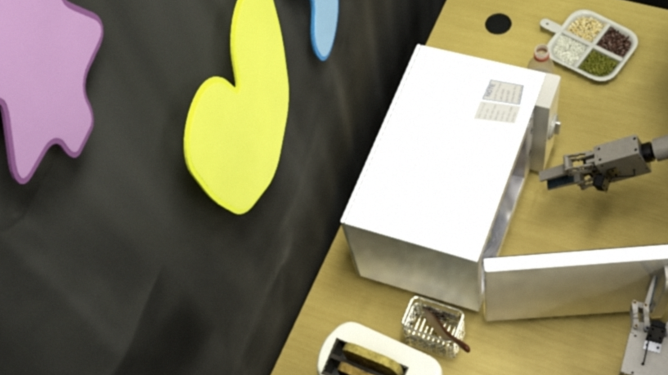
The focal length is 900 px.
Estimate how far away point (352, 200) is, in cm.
165.8
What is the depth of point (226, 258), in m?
1.48
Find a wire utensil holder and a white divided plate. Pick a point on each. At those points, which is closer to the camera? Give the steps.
Wire utensil holder: at (448, 354), depth ≈ 174.5 cm
White divided plate: at (557, 29), depth ≈ 203.3 cm
Comparison: 174.5 < 203.3
Closer to the camera: wire utensil holder
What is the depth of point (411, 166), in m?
1.67
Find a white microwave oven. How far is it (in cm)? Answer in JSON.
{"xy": [432, 158], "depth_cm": 167.3}
